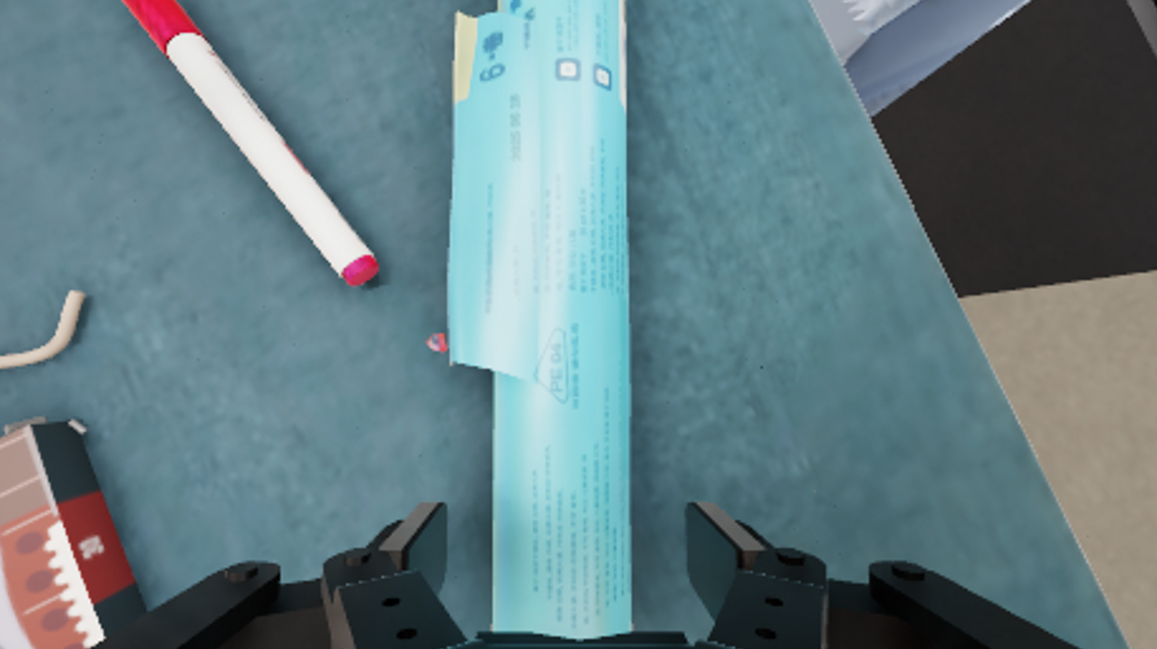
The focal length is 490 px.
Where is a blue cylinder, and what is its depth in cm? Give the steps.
Position in the image: (572, 69)
Opposite edges: (450, 235), (626, 234)
Span in pixels = √((626 - 450)² + (235 - 234)²) = 176 px
Physical span ≈ 5.6 cm
Depth = focal length · physical span / span in pixels = 490 · 5.6 / 176 = 15.6 cm
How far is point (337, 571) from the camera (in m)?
0.089
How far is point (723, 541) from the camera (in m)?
0.108
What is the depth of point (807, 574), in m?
0.088
